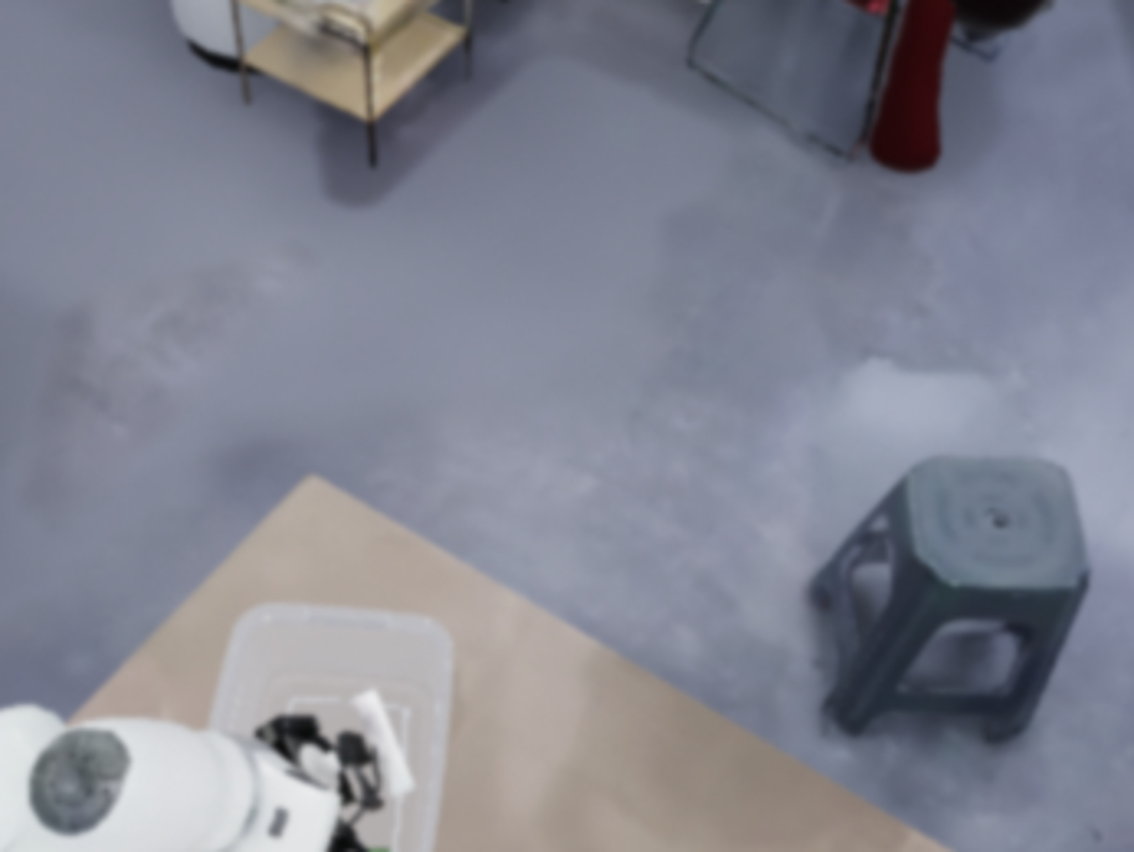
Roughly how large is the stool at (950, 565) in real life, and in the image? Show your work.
True span ~ 43.4 cm
Endpoints: (945, 714), (954, 455)
Span in pixels = sqrt((954 - 945)**2 + (714 - 455)**2) = 259 px
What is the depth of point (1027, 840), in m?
2.283
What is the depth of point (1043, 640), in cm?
213.5
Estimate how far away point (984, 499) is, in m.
2.103
